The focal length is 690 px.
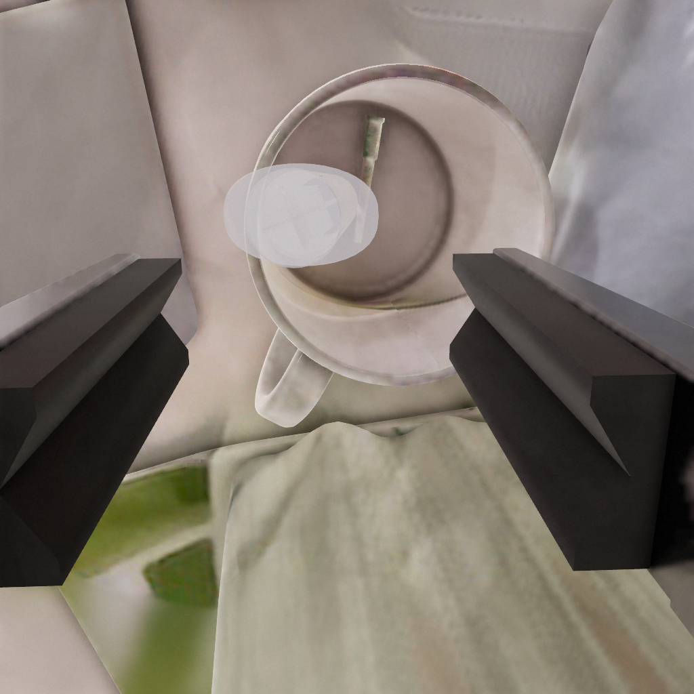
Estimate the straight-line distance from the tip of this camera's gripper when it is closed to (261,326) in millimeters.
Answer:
165

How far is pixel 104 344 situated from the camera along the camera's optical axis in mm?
80

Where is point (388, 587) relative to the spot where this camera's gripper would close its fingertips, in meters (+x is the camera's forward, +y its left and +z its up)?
(0.067, -0.017, -0.076)

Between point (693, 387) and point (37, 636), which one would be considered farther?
point (37, 636)

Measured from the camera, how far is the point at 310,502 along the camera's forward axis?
24.9 cm

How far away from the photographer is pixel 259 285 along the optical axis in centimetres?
18.2

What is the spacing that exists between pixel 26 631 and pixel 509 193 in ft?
0.959

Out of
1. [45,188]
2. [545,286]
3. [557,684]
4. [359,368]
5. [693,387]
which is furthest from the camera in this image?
[45,188]

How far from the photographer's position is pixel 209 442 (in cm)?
30.5

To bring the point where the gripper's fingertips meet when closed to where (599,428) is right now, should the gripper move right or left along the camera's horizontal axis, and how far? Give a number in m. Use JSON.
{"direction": "right", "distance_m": 0.029}

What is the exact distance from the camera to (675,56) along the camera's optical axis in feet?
0.657

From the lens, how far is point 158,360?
0.370ft

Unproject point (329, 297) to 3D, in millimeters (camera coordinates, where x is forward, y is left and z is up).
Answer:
(279, 7, 20)

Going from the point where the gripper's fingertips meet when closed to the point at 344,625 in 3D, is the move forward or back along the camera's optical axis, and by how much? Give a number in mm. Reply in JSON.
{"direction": "forward", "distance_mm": 55}

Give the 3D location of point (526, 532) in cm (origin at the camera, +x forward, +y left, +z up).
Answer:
(22.0, -5.7, -5.9)

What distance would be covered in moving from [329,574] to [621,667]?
82 millimetres

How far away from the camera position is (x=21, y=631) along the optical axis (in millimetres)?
324

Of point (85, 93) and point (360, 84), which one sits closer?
point (360, 84)

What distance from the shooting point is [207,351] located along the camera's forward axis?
29.2cm

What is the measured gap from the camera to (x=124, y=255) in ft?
0.400

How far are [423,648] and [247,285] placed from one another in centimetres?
16.2

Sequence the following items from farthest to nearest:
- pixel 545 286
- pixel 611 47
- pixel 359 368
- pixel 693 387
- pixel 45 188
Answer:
pixel 45 188 > pixel 611 47 > pixel 359 368 > pixel 545 286 > pixel 693 387

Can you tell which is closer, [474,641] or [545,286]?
[545,286]

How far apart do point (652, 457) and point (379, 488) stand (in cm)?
19.4

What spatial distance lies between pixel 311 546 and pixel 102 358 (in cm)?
15.7

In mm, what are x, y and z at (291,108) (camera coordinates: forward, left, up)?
(267, 21, 92)

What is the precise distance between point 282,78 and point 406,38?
0.050 m
